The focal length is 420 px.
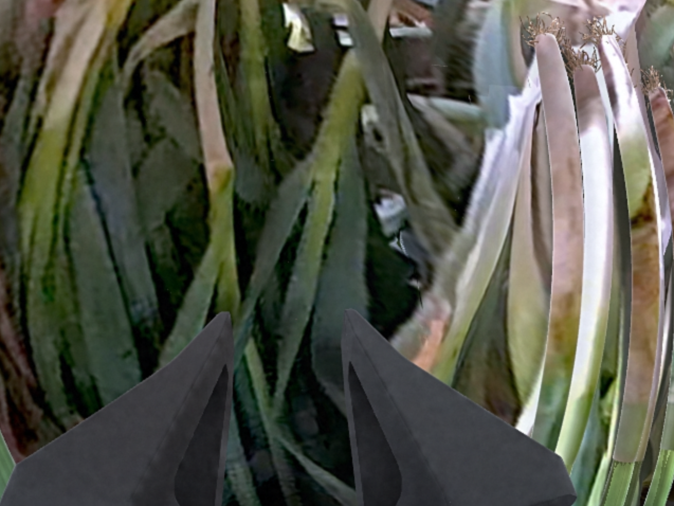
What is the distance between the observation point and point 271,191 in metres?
0.25

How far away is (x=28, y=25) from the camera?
0.455 feet

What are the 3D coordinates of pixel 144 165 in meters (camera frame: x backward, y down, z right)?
(-0.193, -0.044, -0.097)

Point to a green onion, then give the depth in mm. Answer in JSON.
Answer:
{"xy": [562, 145], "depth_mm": 216}

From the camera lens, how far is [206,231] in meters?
0.21

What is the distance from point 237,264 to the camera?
0.751ft

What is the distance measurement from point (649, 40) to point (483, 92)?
21.5 cm

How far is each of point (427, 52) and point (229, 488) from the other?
13.40 inches

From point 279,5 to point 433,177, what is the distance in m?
0.16

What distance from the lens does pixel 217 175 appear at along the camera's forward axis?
0.695 feet

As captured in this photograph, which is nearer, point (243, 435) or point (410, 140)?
point (243, 435)

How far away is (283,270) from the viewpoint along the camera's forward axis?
255 mm

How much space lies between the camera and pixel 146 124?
0.19 meters

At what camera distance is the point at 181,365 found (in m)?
0.08

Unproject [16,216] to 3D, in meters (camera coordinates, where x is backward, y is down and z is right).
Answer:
(-0.150, -0.016, -0.144)

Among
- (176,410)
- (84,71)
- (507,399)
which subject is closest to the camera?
(176,410)

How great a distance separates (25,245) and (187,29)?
14.1cm

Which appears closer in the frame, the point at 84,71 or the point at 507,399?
the point at 84,71
